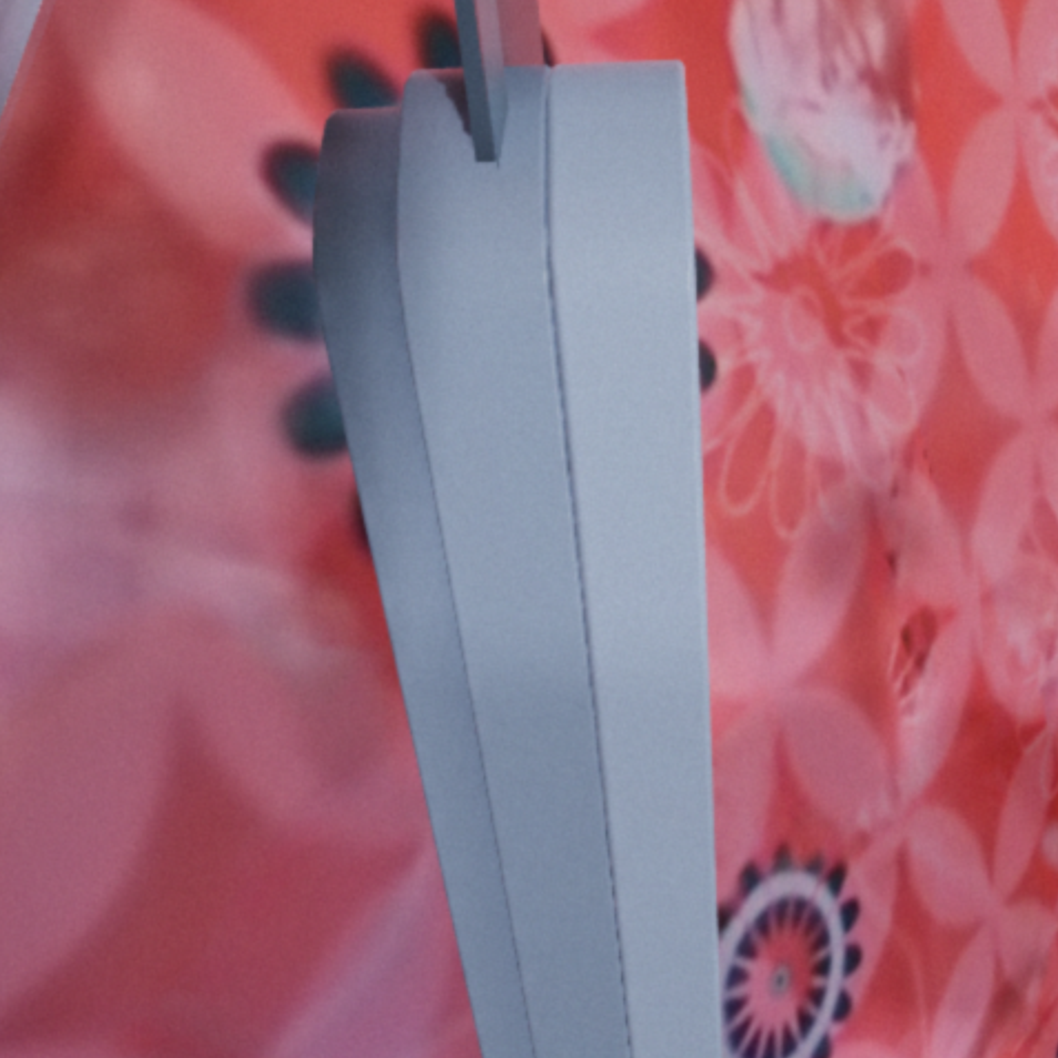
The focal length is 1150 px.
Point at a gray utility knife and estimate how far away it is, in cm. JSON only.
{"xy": [533, 548], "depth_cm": 3.5}
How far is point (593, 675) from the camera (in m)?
0.038
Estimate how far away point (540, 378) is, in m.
0.032
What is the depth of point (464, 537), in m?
0.035
